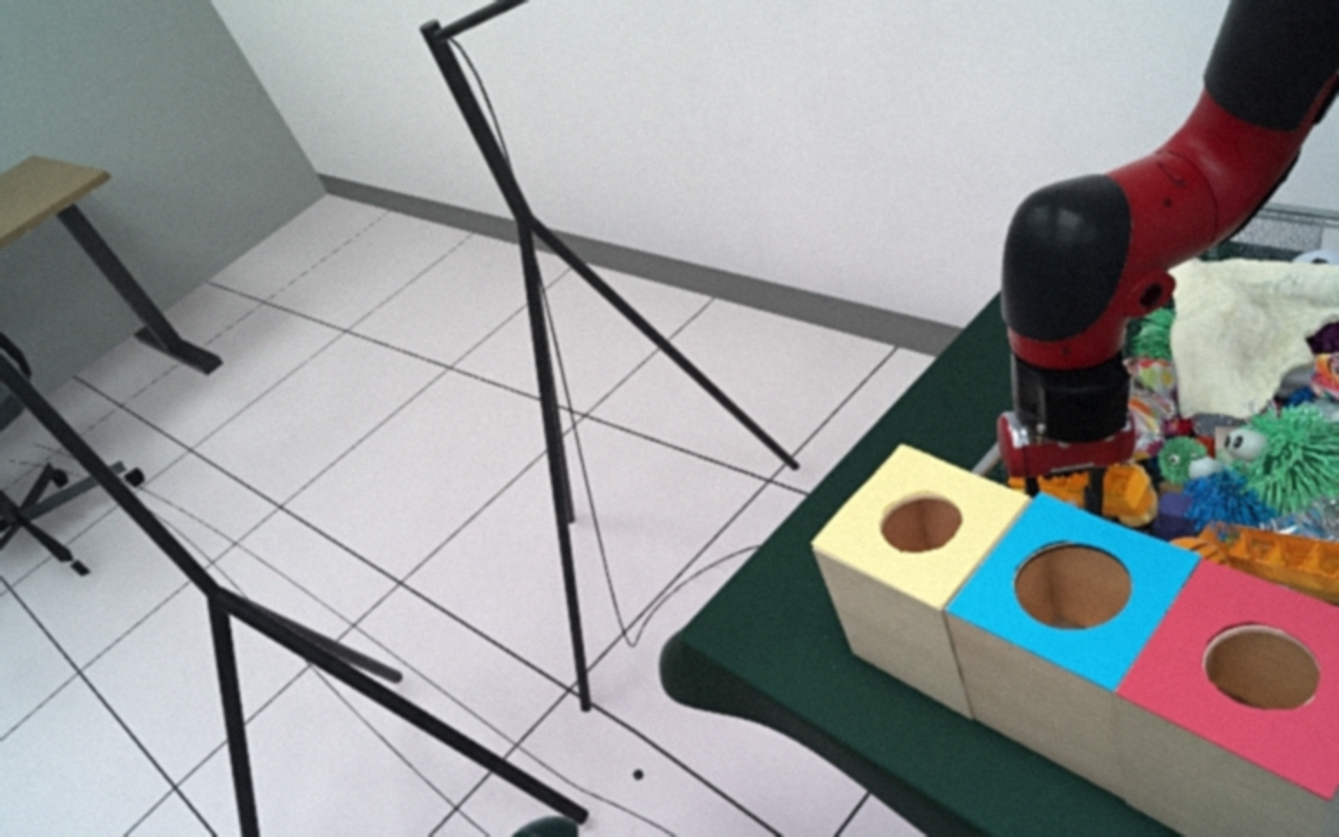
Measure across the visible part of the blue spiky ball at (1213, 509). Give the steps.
Actual size ≈ 5.8 cm
Edges: (1196, 528), (1244, 479)
Size in the image = √((1244 − 1196)² + (528 − 479)²) = 69 px
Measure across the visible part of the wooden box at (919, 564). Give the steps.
Actual size ≈ 19.5 cm
Edges: (877, 667), (959, 469)
Size in the image = √((959 − 877)² + (667 − 469)²) = 214 px
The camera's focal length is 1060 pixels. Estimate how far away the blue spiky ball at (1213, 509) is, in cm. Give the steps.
Distance from the camera = focal length × actual size / size in the image = 1060 × 5.8 / 69 = 89.1 cm
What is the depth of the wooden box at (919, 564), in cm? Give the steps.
Distance from the camera = focal length × actual size / size in the image = 1060 × 19.5 / 214 = 96.6 cm
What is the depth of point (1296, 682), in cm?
75.0
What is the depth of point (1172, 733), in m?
0.677
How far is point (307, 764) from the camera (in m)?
2.113
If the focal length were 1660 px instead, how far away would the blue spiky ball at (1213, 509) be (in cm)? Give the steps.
Distance from the camera = focal length × actual size / size in the image = 1660 × 5.8 / 69 = 139.5 cm
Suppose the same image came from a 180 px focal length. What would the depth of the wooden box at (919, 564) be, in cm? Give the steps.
Distance from the camera = focal length × actual size / size in the image = 180 × 19.5 / 214 = 16.4 cm
